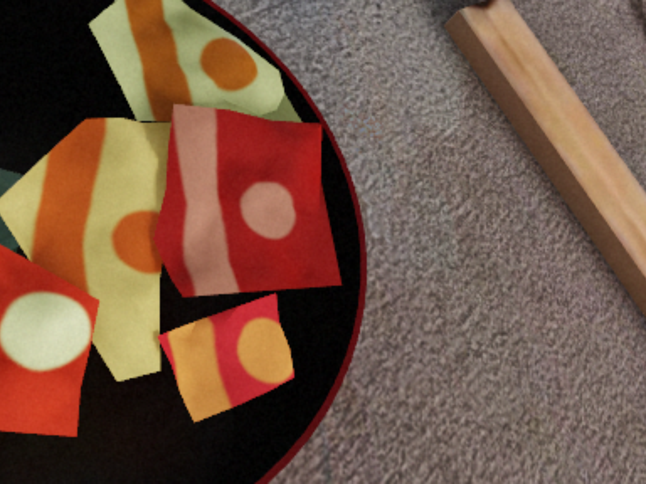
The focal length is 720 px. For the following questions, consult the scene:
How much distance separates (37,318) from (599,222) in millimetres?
406

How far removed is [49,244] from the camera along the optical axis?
0.825 ft

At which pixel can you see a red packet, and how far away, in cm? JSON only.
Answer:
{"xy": [263, 215], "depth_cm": 29.4}

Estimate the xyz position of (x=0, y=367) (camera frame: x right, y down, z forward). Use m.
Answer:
(-0.101, 0.039, 0.228)

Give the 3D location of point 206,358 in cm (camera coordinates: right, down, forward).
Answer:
(-4.2, 4.2, 26.1)

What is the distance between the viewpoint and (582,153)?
1.726ft

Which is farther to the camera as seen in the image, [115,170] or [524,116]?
[524,116]

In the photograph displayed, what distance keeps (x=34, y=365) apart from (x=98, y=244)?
49mm

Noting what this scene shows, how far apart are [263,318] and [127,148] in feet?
0.269

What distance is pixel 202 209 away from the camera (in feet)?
0.910

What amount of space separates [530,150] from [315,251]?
28.9 cm

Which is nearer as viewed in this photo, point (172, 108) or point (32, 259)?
point (32, 259)

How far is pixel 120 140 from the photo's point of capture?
0.892ft

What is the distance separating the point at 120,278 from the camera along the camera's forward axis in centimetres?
25.7

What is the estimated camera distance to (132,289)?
0.255 meters

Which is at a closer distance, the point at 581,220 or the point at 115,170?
the point at 115,170

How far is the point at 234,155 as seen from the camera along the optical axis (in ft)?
0.970

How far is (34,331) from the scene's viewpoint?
231 mm
